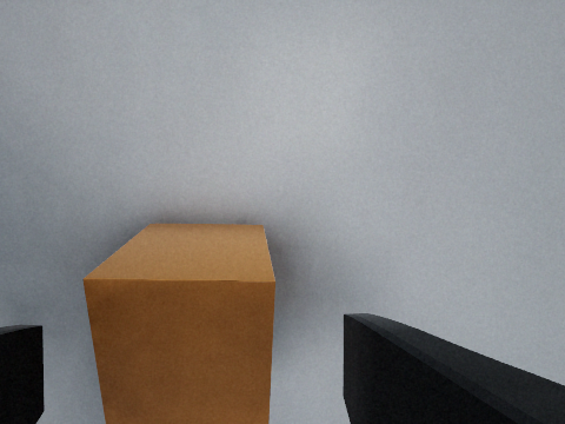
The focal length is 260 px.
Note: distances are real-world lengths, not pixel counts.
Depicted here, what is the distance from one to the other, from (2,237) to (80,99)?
5.8 centimetres

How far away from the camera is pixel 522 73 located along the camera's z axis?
0.304ft

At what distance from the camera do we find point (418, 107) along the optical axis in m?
0.090

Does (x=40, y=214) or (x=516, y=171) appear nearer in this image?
(x=40, y=214)

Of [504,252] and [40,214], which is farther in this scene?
[504,252]

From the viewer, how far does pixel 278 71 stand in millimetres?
81

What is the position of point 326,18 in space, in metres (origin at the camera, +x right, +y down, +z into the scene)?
(0.012, -0.057, 0.079)

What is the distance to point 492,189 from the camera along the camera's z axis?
101 mm

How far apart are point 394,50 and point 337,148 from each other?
3.3cm

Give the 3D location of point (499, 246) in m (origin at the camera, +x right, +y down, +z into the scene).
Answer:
(0.077, 0.013, 0.108)

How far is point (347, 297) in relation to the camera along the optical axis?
105mm

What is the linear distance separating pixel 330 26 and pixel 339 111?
0.079 ft

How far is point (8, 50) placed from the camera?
6.7 centimetres

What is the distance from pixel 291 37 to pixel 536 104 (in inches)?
3.19

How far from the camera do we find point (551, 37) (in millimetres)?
91

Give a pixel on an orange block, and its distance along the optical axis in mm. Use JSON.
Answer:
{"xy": [151, 350], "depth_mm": 54}

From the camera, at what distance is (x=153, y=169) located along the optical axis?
8.2 cm
